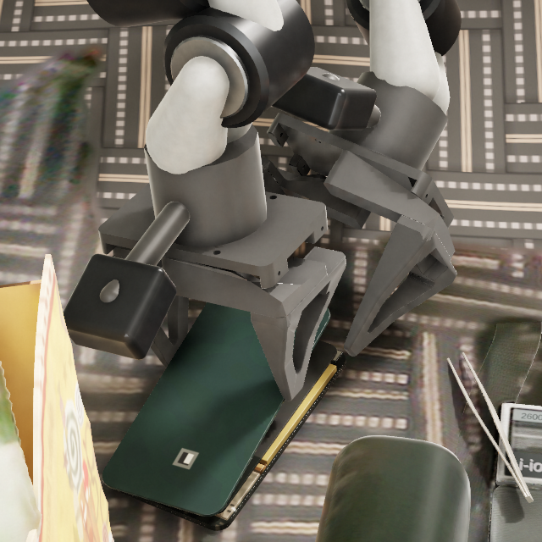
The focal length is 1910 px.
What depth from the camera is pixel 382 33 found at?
3.496 ft

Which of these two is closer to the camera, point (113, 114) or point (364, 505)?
point (364, 505)

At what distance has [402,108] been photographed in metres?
1.056

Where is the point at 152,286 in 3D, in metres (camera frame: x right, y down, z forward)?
(-0.055, 0.007, 0.893)

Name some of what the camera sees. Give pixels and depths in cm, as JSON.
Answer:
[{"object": "silver metal tweezers", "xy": [491, 408], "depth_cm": 102.1}, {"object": "dark green phone cover", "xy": [221, 412], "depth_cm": 99.9}, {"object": "yellow-edged slab", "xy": [293, 419], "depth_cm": 101.7}]

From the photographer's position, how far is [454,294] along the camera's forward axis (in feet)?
3.649

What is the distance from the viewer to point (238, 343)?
1029 millimetres

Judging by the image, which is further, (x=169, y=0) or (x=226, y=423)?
(x=226, y=423)

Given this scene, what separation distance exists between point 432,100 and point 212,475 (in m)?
0.256

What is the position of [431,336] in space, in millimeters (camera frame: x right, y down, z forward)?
(91, 37, 1083)

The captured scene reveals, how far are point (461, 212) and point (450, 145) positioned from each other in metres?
0.050

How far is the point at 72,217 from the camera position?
113.9 cm

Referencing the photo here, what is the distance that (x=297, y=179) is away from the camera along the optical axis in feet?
3.633

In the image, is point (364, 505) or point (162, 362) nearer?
point (364, 505)

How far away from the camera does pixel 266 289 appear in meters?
0.935

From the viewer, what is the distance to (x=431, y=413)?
3.396 feet

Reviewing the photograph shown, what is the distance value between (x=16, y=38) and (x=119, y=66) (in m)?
0.073
